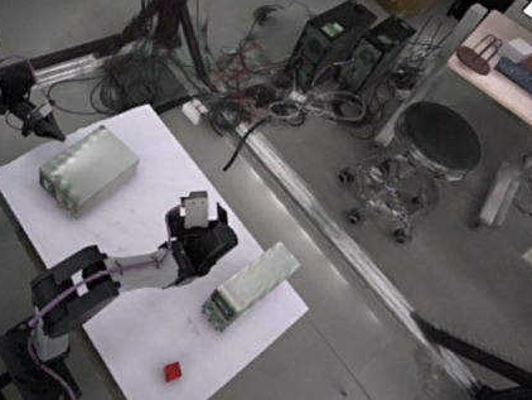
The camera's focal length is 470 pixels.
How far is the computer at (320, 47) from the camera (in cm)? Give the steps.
Physical size ≈ 53.0 cm
Endpoints: (295, 82), (356, 1)
Apparent size = √((356 - 295)² + (82 - 1)²) = 101 px
Depth = focal length × physical size / apparent size = 470 × 53.0 / 101 = 246.6 cm
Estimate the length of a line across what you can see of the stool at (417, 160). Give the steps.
Physical size ≈ 63.9 cm
Endpoints: (355, 224), (461, 116)
Apparent size = √((461 - 355)² + (224 - 116)²) = 151 px
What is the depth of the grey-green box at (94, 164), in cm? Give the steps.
Physical size ≈ 23.5 cm
Endpoints: (53, 197), (123, 142)
Apparent size = √((123 - 53)² + (197 - 142)²) = 89 px
Depth = focal length × physical size / apparent size = 470 × 23.5 / 89 = 124.1 cm
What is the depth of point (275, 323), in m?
1.220
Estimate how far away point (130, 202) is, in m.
1.311
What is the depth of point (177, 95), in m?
2.322
